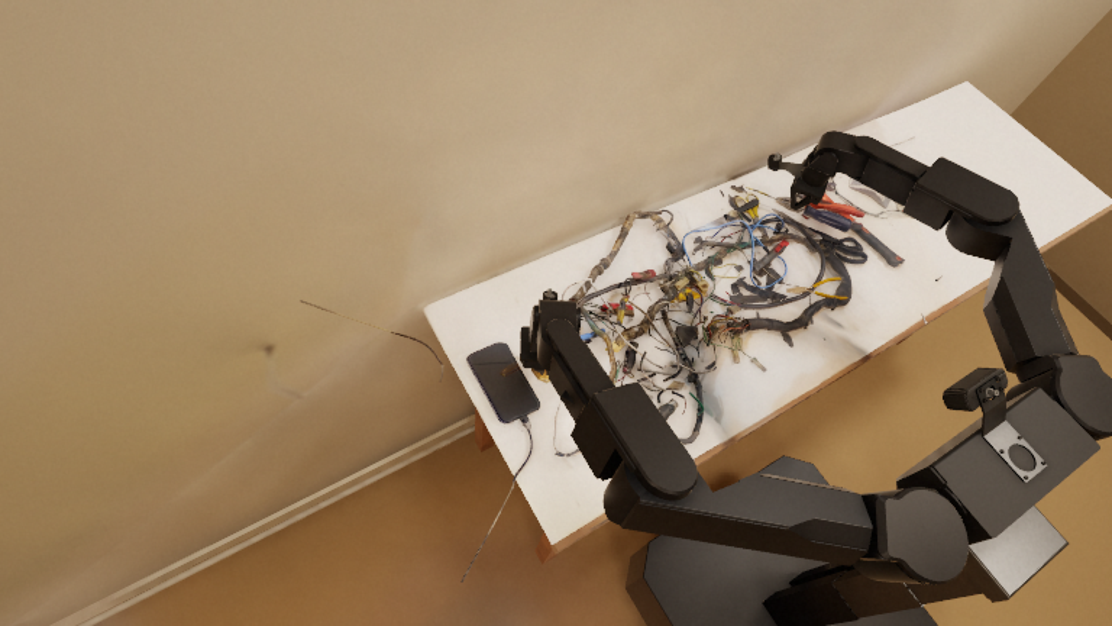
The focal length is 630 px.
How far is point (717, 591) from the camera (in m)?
1.574
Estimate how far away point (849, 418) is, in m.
2.158
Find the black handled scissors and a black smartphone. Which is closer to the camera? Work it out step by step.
Black handled scissors: at (830, 241), depth ≈ 146.0 cm
Black smartphone: at (519, 393), depth ≈ 116.5 cm
Compare the depths: 116.5 < 146.0
Answer: black smartphone
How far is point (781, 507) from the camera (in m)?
0.791
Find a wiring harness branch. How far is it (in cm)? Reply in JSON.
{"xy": [663, 226], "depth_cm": 139.7}
